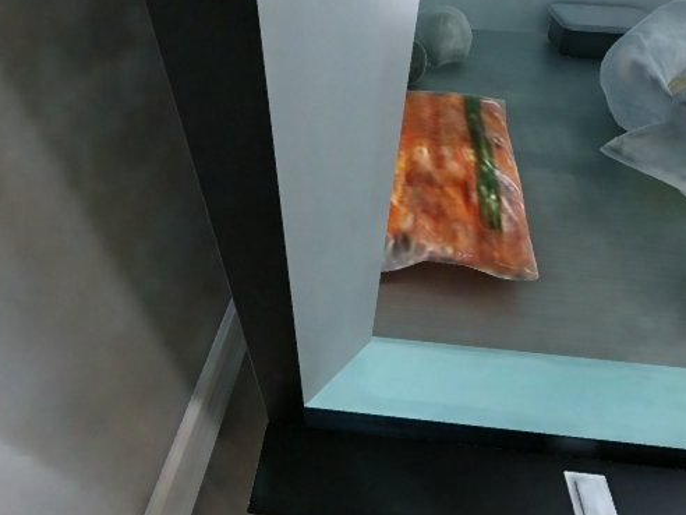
Work out which of pixel <357, 204> and pixel <622, 131> is closer to the camera.
Options: pixel <622, 131> | pixel <357, 204>
=> pixel <357, 204>
From the viewpoint of this shot, is pixel <399, 250> under 40 cm away?
Options: Yes | No
=> Yes
Camera distance of pixel <183, 377>?
Options: 87 cm | 58 cm | 26 cm | 39 cm
=> 58 cm
For this image, determine the depth of pixel <57, 433>.
Options: 35 cm | 69 cm | 17 cm | 9 cm
=> 35 cm
In terms of depth, which comes first from the camera: pixel <545, 101> or pixel <262, 498>?
Options: pixel <262, 498> | pixel <545, 101>
=> pixel <262, 498>
Give the 3D distance separating pixel <357, 204> and pixel <57, 433>.
Options: 36 cm | 62 cm
=> 36 cm
